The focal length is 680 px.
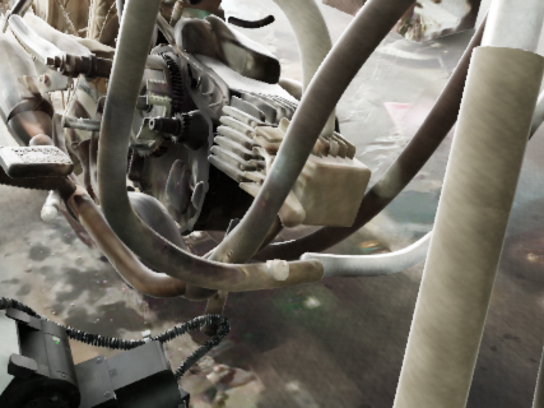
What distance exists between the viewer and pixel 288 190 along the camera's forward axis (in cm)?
54.6

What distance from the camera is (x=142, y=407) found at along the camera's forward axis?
0.561 m

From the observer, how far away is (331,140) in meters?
0.613

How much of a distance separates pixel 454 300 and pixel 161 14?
54.1 cm

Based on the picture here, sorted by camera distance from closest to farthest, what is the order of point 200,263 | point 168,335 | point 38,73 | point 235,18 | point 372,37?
1. point 372,37
2. point 200,263
3. point 168,335
4. point 235,18
5. point 38,73

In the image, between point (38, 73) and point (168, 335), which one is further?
point (38, 73)

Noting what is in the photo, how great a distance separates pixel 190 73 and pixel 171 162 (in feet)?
0.350

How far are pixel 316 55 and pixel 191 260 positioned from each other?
223 mm

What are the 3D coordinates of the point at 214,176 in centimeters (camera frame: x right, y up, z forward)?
(-5.9, 2.8, 70.0)

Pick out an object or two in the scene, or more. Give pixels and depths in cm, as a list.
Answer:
- motorcycle (257,145): 63.1 cm

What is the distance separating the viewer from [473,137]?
373mm

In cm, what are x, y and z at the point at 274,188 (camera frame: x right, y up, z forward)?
(0.2, 1.3, 54.1)

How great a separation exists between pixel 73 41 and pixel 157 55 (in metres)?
0.188

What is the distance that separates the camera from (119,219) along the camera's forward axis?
0.494 meters

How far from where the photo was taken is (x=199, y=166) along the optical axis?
732 millimetres

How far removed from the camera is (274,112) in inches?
24.91

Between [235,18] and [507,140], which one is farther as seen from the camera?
[235,18]

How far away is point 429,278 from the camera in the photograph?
38.7cm
